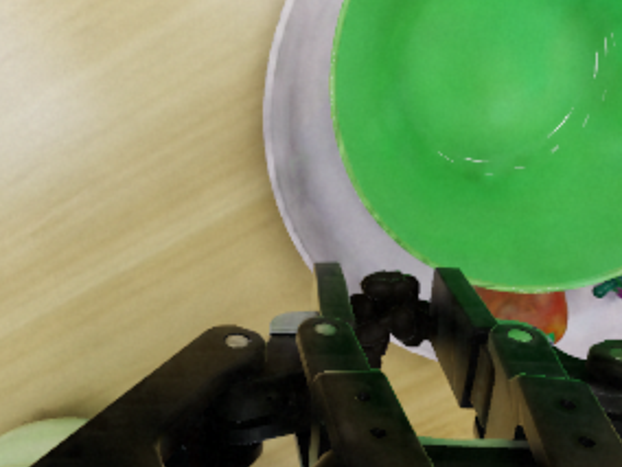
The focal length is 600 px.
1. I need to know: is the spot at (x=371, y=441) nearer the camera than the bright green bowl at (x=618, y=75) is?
Yes.
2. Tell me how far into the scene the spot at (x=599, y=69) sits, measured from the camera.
10.6in.
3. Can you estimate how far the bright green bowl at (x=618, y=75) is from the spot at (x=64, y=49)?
9.4in.
